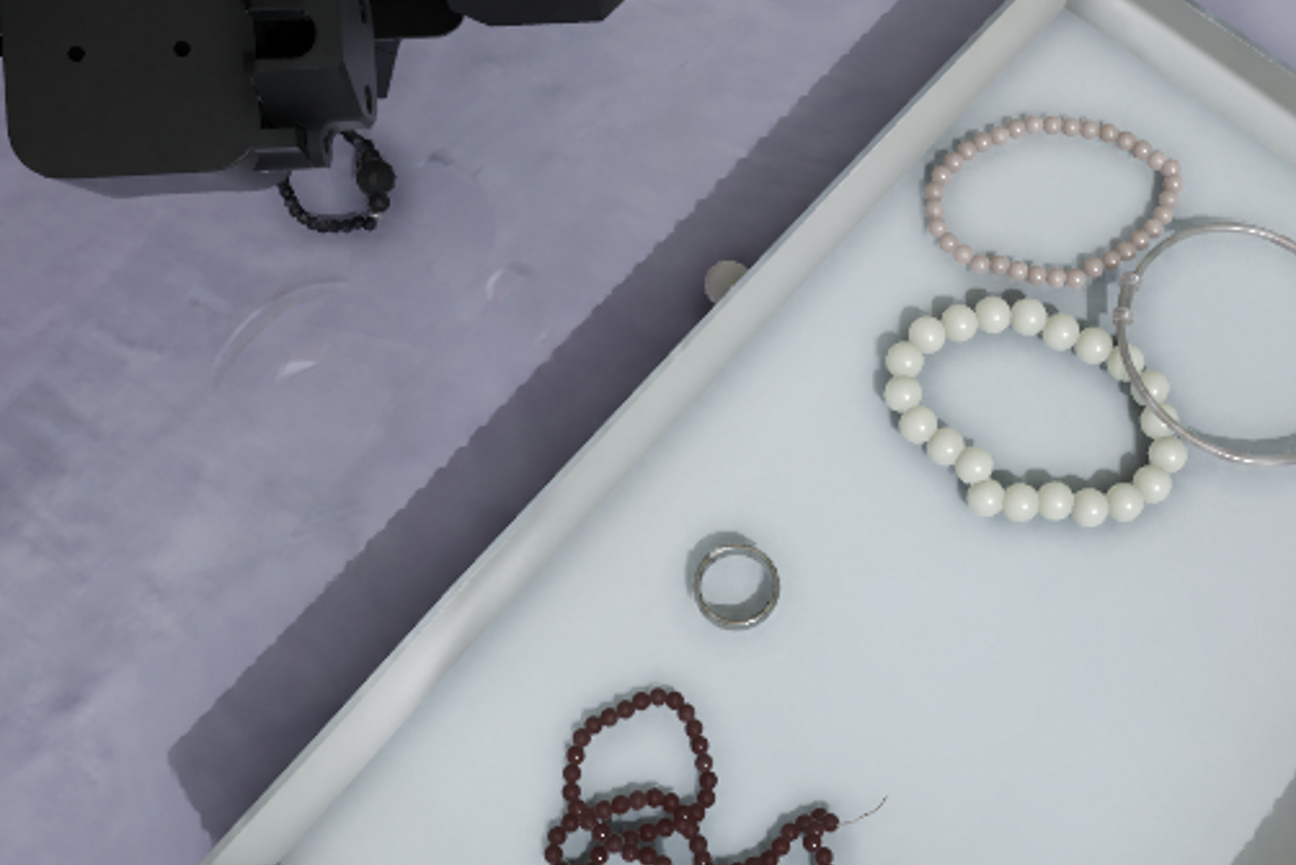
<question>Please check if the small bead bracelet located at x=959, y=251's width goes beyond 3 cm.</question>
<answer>yes</answer>
